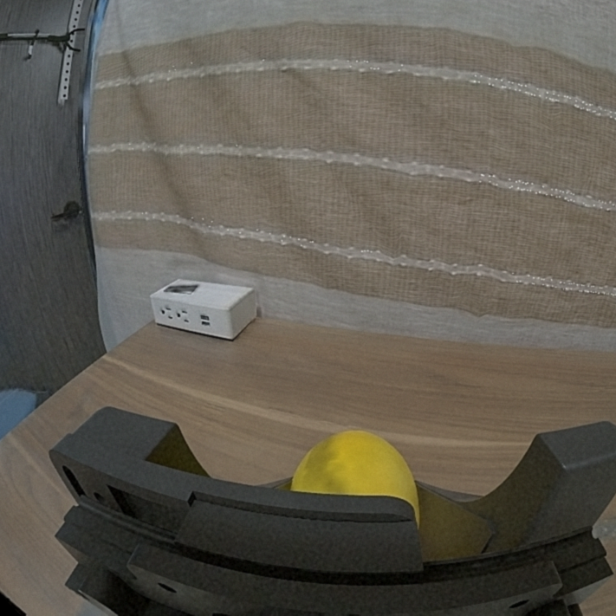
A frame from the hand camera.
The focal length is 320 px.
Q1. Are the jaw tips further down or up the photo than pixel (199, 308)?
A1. down

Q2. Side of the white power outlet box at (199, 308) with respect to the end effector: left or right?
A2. left

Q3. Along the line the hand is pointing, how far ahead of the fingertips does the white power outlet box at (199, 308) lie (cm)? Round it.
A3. 24

